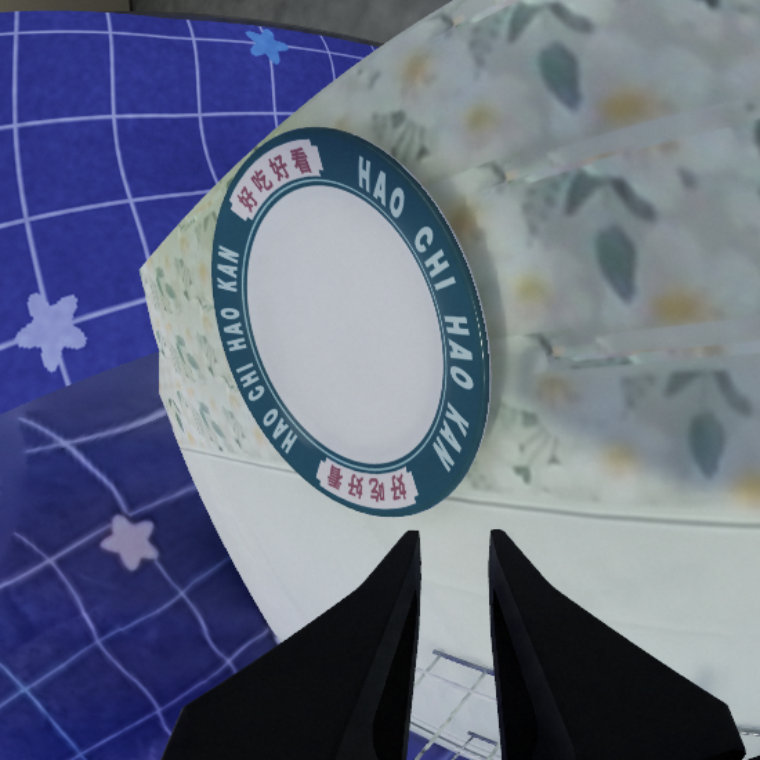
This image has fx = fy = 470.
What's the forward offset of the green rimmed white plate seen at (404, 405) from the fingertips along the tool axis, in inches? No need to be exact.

4 in.

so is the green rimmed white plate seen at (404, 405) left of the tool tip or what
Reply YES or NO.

YES.

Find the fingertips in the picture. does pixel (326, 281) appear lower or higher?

Higher.

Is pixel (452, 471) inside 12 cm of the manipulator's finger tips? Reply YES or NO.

YES.

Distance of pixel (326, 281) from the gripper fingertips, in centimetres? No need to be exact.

14 cm.

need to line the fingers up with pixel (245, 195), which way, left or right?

Left.

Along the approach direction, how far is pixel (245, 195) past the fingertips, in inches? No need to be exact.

5 in.

